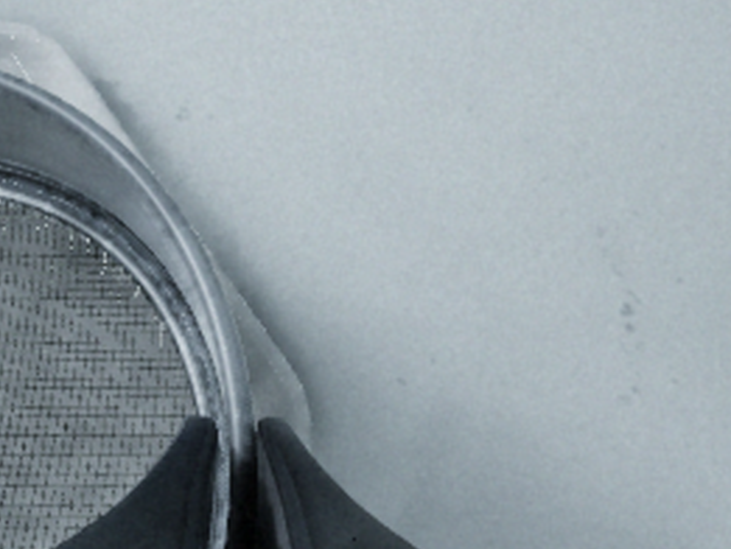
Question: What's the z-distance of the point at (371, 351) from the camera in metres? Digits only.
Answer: 0.189

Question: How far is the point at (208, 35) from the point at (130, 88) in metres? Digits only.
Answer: 0.037

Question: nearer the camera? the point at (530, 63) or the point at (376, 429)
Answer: point at (376, 429)

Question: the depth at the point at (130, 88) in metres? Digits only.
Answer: 0.202

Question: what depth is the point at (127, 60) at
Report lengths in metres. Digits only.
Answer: 0.205

